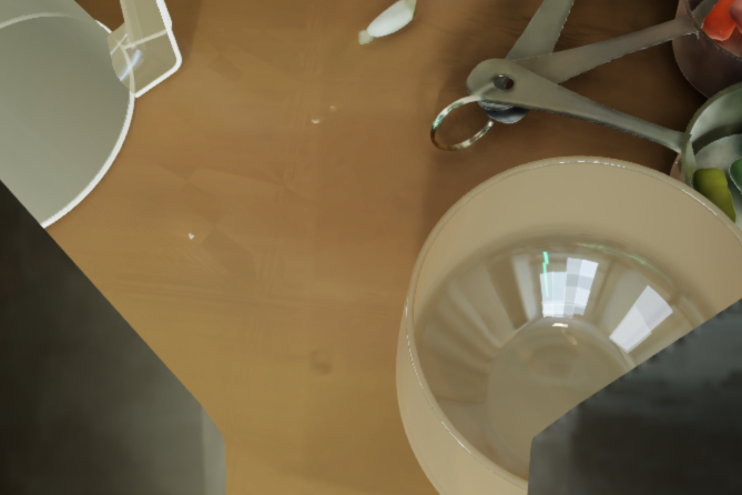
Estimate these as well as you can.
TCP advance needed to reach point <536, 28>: 192 mm.
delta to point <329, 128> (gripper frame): Left 6 mm, up 16 mm, forward 217 mm.
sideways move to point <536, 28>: Right 71 mm.
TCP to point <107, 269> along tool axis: 202 mm.
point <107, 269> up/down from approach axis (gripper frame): Down 42 mm.
